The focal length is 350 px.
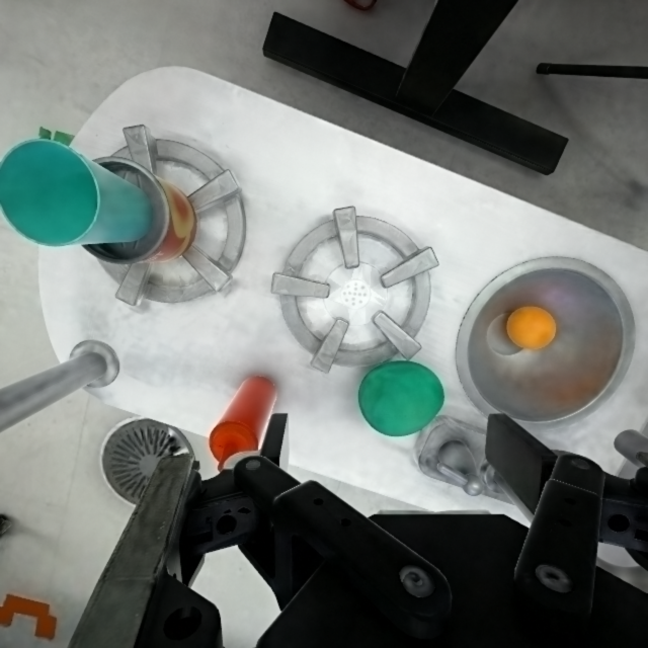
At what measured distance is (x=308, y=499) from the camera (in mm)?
85

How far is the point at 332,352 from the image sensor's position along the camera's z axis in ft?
0.983

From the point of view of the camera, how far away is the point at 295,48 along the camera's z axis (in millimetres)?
651

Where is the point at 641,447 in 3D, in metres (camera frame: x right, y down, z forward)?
(0.205, 0.080, 0.229)

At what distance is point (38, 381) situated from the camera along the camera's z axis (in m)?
0.249

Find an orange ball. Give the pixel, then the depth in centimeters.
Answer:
(527, 323), 34.8 centimeters

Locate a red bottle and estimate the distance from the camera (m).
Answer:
(259, 398), 0.286 m

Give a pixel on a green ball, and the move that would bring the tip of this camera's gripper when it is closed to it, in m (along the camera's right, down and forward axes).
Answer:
(414, 397), offset (0.042, 0.011, 0.103)

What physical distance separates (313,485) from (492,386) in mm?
336

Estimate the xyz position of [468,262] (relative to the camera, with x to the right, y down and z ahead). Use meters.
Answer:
(0.128, -0.054, 0.313)

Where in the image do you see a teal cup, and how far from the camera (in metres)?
(77, 205), 0.215 metres

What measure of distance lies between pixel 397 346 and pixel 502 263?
12.2 centimetres

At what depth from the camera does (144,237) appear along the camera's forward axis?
237 millimetres

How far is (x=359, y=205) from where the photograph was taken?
303mm

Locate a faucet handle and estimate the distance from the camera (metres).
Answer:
[454, 453], 0.310 metres

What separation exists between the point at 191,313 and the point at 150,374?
0.070 meters

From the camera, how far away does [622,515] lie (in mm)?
102

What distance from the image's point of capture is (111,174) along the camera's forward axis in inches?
7.51

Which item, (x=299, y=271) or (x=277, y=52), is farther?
(x=277, y=52)

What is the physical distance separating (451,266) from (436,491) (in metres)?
0.221

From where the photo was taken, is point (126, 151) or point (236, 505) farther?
point (126, 151)

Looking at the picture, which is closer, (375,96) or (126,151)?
(126,151)
